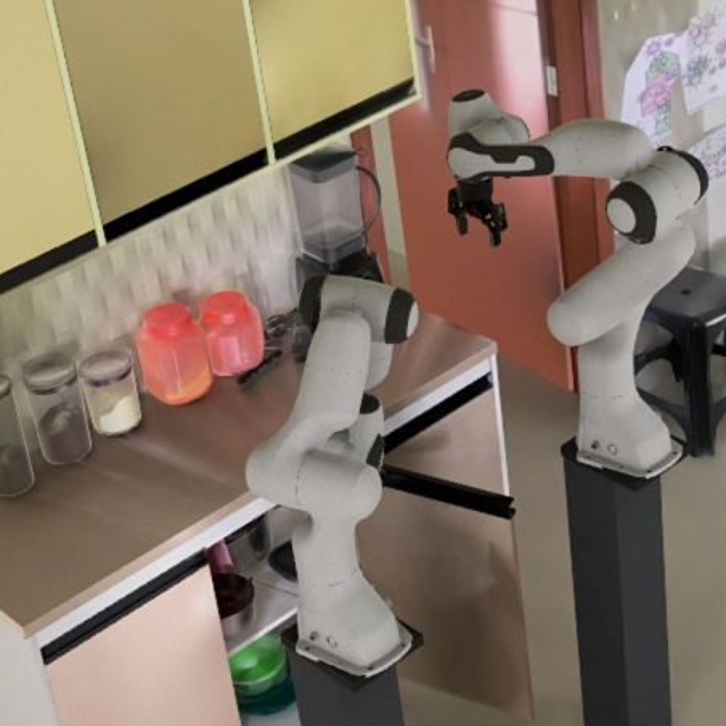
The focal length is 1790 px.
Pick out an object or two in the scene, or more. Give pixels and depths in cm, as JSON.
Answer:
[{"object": "wall cabinet door", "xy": [124, 31], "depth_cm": 326.5}]

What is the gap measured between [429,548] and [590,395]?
50.5 cm

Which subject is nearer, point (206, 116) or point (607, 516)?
point (206, 116)

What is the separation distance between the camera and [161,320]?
388.5 centimetres

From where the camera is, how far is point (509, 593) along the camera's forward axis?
377.7 cm

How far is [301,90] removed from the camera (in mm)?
3600

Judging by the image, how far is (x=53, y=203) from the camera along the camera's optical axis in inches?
129.26

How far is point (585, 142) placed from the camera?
331.0 centimetres

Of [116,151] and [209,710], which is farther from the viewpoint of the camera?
[209,710]

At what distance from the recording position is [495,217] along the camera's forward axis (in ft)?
12.019

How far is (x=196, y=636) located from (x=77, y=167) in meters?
1.024

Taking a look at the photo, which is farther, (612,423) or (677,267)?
(612,423)

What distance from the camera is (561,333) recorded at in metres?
3.483

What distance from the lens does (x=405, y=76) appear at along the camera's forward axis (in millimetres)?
3783

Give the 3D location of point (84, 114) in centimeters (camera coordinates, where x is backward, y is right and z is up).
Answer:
(-326.5, -51.1, 45.4)

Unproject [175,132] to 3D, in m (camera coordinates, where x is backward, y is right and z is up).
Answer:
(-3.420, -0.359, 0.442)

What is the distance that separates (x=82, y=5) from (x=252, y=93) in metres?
0.451

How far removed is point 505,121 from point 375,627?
1026 mm
